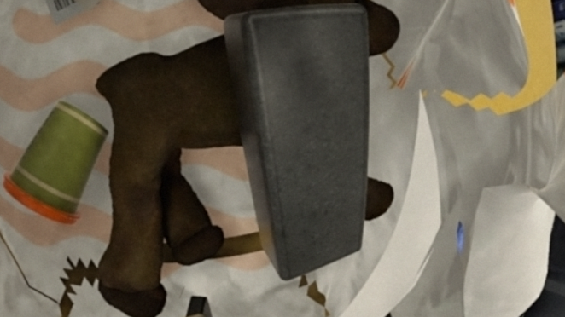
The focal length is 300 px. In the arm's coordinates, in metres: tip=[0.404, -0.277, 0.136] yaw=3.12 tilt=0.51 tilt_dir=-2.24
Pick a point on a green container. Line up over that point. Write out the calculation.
Green container: at (61, 176)
Spot straight below the gripper: (254, 258)
Offset right in the picture ≈ -0.104 m
Offset up in the picture ≈ 0.056 m
Picture right, in the arm's axes = (cos(yaw), sin(yaw)) = (cos(3.12), sin(3.12)) = (-1.000, 0.022)
Picture up, in the arm's axes = (-sin(yaw), cos(yaw)) = (-0.022, -1.000)
Move = offset right × picture right + offset up × picture up = -0.104 × (-1.000, 0.022) + 0.056 × (-0.022, -1.000) = (0.103, -0.058) m
Goal = tip + move = (0.404, -0.277) + (0.103, -0.058) = (0.507, -0.335) m
Distance to move = √(0.103² + (-0.058)²) = 0.118 m
Lined up to begin with (within 0.02 m)? 0.118 ≥ 0.02, so no
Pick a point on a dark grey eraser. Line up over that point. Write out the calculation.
Dark grey eraser: at (324, 157)
Spot straight below the gripper: (254, 258)
Offset right in the picture ≈ 0.014 m
Offset up in the picture ≈ 0.063 m
Picture right, in the arm's axes = (cos(yaw), sin(yaw)) = (cos(3.12), sin(3.12)) = (-1.000, 0.022)
Picture up, in the arm's axes = (-sin(yaw), cos(yaw)) = (-0.022, -1.000)
Move = offset right × picture right + offset up × picture up = 0.014 × (-1.000, 0.022) + 0.063 × (-0.022, -1.000) = (-0.015, -0.063) m
Goal = tip + move = (0.404, -0.277) + (-0.015, -0.063) = (0.389, -0.340) m
Distance to move = √((-0.015)² + (-0.063)²) = 0.065 m
Lined up to begin with (within 0.02 m)? 0.065 ≥ 0.02, so no
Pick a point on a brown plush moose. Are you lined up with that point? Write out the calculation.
Brown plush moose: at (170, 112)
Spot straight below the gripper: (254, 258)
Offset right in the picture ≈ -0.047 m
Offset up in the picture ≈ 0.082 m
Picture right, in the arm's axes = (cos(yaw), sin(yaw)) = (cos(3.12), sin(3.12)) = (-1.000, 0.022)
Picture up, in the arm's axes = (-sin(yaw), cos(yaw)) = (-0.022, -1.000)
Move = offset right × picture right + offset up × picture up = -0.047 × (-1.000, 0.022) + 0.082 × (-0.022, -1.000) = (0.045, -0.083) m
Goal = tip + move = (0.404, -0.277) + (0.045, -0.083) = (0.449, -0.360) m
Distance to move = √(0.045² + (-0.083)²) = 0.094 m
Lined up (within 0.02 m)? 0.094 ≥ 0.02, so no
